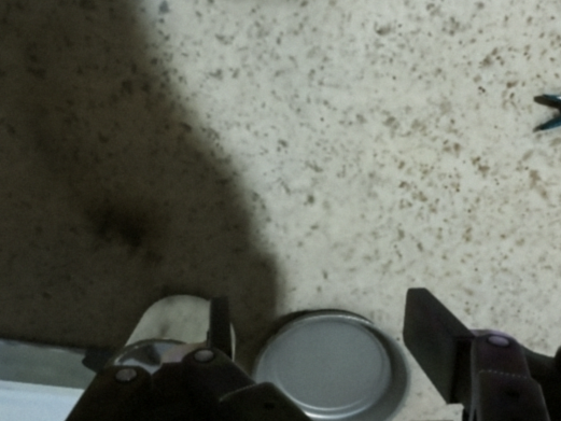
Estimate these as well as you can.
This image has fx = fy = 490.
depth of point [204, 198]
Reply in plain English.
Close to 38.6 centimeters.
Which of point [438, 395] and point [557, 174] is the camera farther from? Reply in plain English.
Point [438, 395] sits farther back.
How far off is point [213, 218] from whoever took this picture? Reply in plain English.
It's roughly 39.2 centimeters from the lens.
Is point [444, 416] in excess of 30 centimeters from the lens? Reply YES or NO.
YES
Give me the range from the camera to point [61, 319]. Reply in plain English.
Estimated at 42.5 centimeters.
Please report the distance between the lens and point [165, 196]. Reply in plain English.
Looks like 38.6 centimeters.
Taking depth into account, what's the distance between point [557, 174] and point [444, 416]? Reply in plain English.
approx 23.6 centimeters
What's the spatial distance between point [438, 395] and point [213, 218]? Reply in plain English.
They're about 26.3 centimeters apart.
